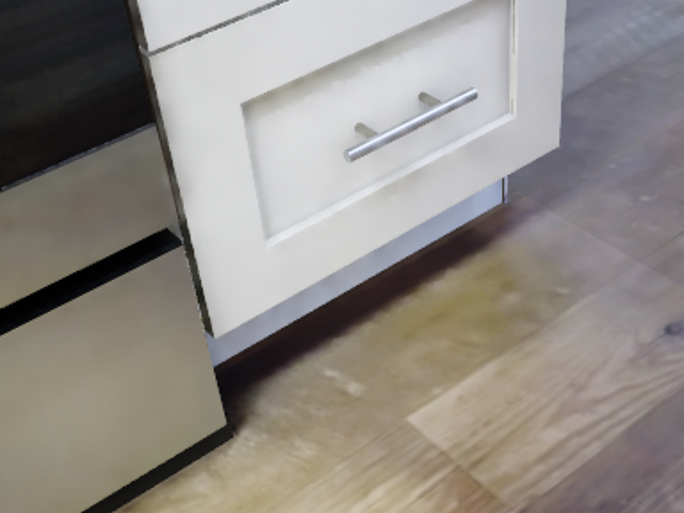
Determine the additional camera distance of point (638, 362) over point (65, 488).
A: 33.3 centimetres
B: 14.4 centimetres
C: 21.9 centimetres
B
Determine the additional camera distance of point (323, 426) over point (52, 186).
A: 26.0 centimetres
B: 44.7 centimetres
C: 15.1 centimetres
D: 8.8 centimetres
A
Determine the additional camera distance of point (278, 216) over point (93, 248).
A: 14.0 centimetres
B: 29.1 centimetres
A
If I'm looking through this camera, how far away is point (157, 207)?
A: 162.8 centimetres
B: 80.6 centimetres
B
